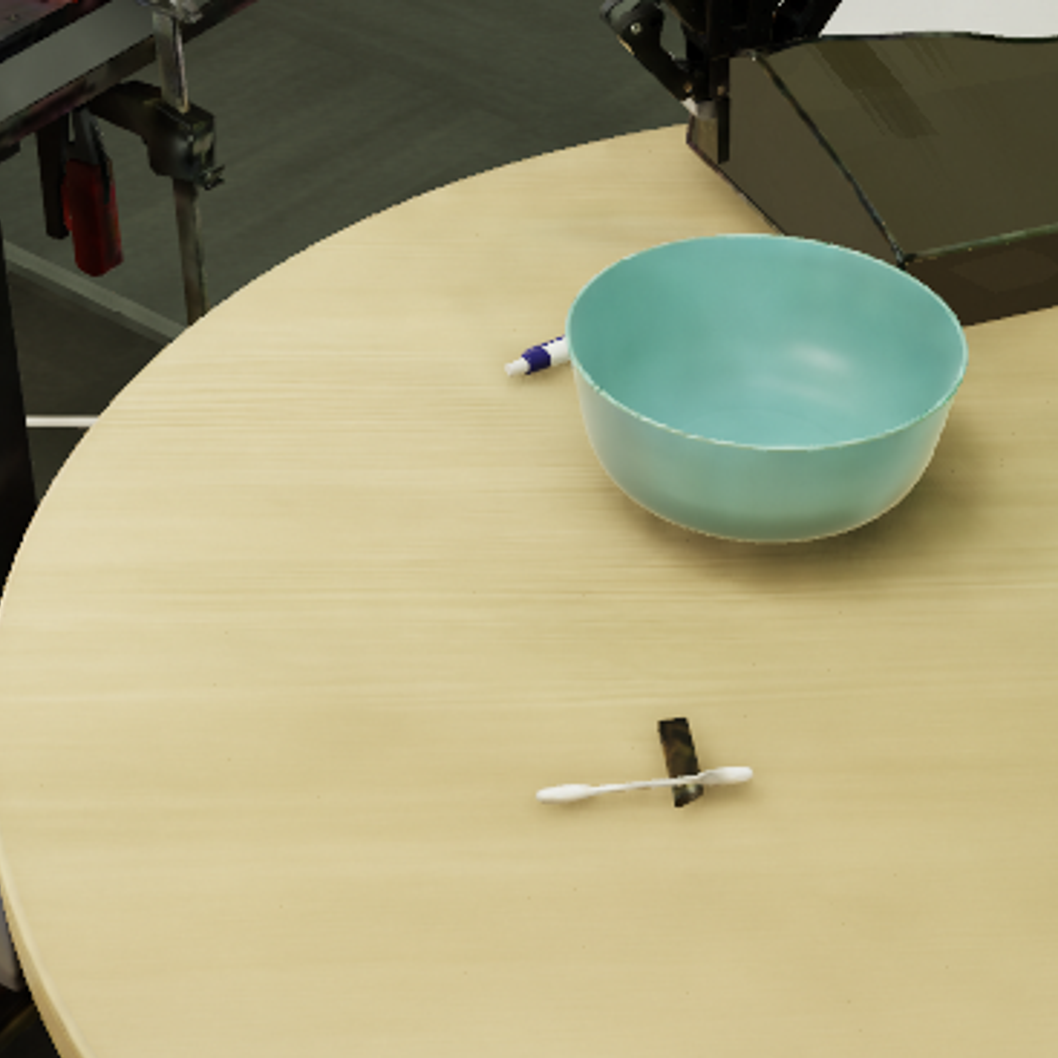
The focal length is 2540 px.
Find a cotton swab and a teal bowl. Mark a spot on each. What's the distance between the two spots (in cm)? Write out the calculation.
Cotton swab: pixel (569, 788), depth: about 94.0 cm
Teal bowl: pixel (753, 390), depth: about 115.9 cm
Difference in the image plane: about 18.2 cm
Depth difference = 115.9 - 94.0 = 21.9 cm
Distance = sqrt(difference in the image plane^2 + depth difference^2) = sqrt(18.2^2 + 21.9^2) = 28.5 cm
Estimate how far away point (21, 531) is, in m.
1.571
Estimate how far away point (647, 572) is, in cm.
105.8
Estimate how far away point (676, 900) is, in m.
0.906
